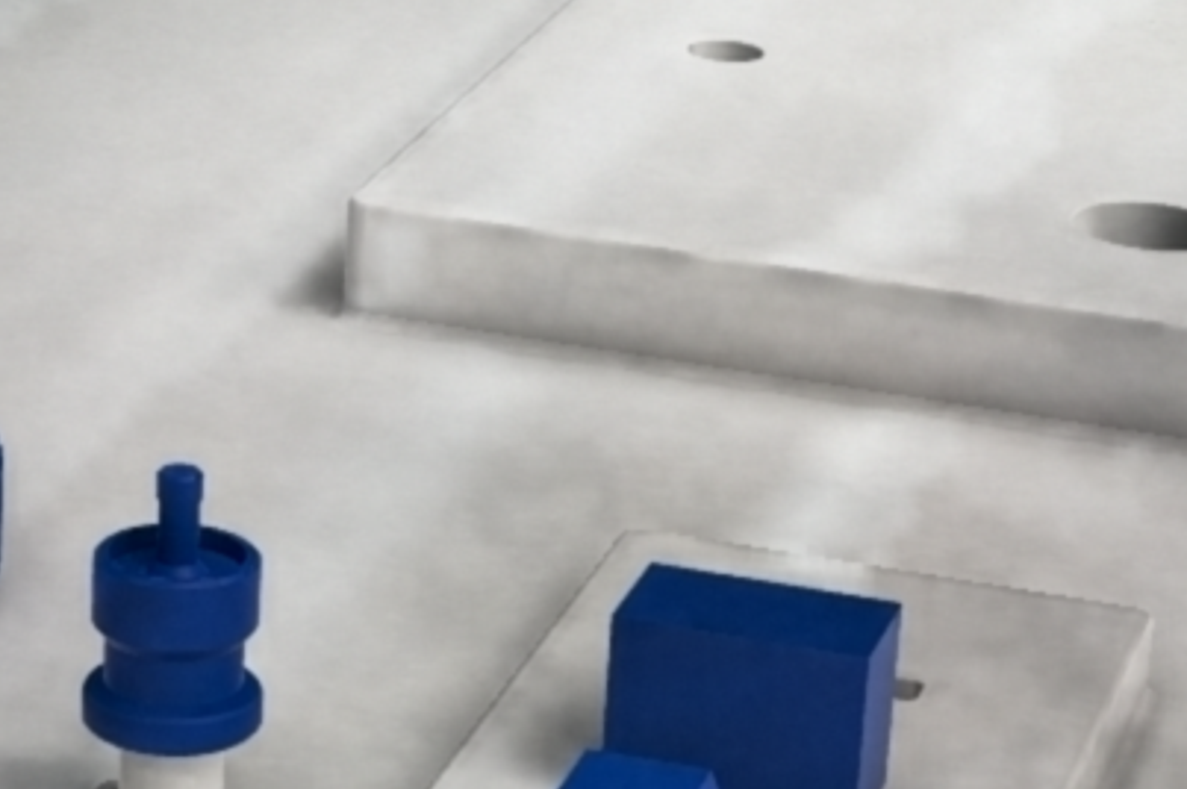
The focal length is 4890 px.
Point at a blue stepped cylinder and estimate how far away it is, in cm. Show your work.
Position in the image: (178, 587)
Opposite edges: (173, 465), (173, 755)
Size in the image = 755 - 465 = 290 px
Physical size ≈ 2.3 cm
Distance from the camera = focal length * physical size / size in the image = 4890 * 2.3 / 290 = 38.8 cm
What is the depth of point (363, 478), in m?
0.478
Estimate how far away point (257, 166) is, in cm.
56.8
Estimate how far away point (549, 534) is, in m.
0.468
